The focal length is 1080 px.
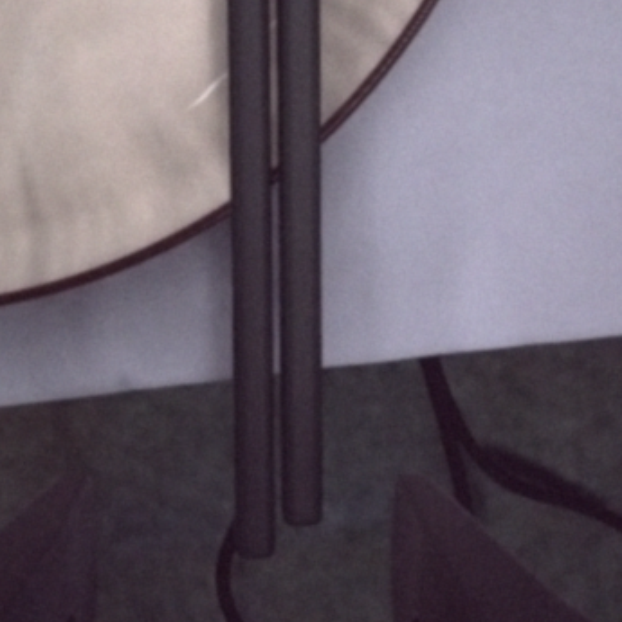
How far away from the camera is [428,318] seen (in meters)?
0.190

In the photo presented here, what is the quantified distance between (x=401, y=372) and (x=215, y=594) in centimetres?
24.3

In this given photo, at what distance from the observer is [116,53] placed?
161mm

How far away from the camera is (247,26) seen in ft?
0.452

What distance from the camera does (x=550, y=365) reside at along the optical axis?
0.865m

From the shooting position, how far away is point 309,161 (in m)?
0.143

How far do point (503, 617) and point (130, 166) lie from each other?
0.333ft

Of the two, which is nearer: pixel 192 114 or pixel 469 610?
pixel 469 610

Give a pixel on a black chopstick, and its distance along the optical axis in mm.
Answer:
[249,462], 156 mm

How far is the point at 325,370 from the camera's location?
851 mm

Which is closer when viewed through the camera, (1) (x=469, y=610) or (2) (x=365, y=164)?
(1) (x=469, y=610)

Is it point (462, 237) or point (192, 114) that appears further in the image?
point (462, 237)

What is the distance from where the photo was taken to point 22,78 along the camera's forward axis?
162 millimetres

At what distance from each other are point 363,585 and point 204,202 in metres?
0.800

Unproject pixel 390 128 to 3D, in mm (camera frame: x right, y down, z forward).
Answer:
(13, -30, 179)

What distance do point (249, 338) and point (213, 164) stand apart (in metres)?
0.026

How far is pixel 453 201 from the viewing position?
7.24 inches

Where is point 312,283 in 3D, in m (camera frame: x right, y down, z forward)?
(0.000, -0.004, 0.148)
